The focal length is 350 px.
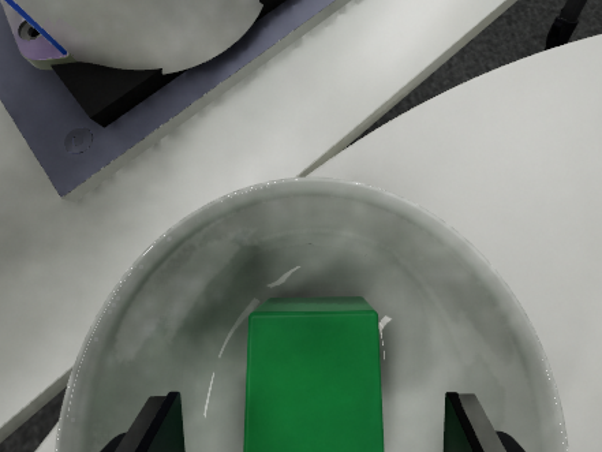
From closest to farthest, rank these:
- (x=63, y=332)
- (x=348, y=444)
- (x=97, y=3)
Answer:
(x=348, y=444)
(x=97, y=3)
(x=63, y=332)

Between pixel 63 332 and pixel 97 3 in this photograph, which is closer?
pixel 97 3

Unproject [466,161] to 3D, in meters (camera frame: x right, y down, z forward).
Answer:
(0.102, -0.042, 0.204)

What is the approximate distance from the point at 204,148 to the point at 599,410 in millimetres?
257

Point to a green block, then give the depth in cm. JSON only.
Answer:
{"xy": [298, 370], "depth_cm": 14.0}

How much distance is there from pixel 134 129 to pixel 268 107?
0.082 metres

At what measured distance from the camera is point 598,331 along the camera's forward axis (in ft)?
0.618

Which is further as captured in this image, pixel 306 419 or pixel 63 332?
pixel 63 332

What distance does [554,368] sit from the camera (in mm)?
188

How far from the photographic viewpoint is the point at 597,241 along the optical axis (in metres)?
0.193

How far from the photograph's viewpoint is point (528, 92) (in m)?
0.206

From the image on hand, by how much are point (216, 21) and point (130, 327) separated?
0.160 meters

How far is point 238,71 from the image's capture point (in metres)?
0.213

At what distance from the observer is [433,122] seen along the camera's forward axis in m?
0.208

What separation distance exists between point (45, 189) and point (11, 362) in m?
0.094

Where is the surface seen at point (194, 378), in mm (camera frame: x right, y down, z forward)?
(-47, 65, 178)

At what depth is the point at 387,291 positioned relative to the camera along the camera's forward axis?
182 millimetres

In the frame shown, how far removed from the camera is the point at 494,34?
3.199 feet
